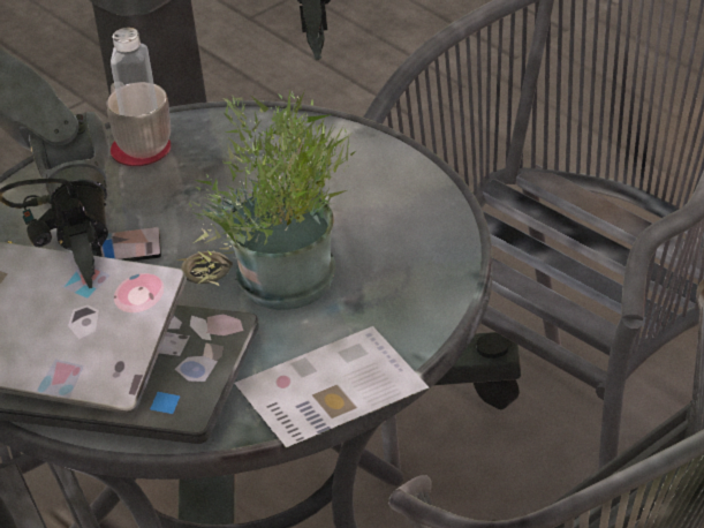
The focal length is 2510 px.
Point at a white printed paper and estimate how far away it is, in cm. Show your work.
Pixel: (318, 400)
Edges: (259, 416), (400, 356)
Span in pixels = √((400 - 259)² + (416 - 356)²) = 153 px
Real span ≈ 20.6 cm
Depth = focal length · real span / span in pixels = 2510 · 20.6 / 153 = 337.9 cm
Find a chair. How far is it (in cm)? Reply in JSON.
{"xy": [531, 247], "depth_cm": 389.5}
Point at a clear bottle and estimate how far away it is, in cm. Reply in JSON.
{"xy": [130, 99], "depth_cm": 358.5}
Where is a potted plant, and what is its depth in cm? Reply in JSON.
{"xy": [281, 239], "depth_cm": 334.9}
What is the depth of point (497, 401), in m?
4.251
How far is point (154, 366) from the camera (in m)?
3.251
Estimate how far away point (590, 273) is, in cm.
382.9
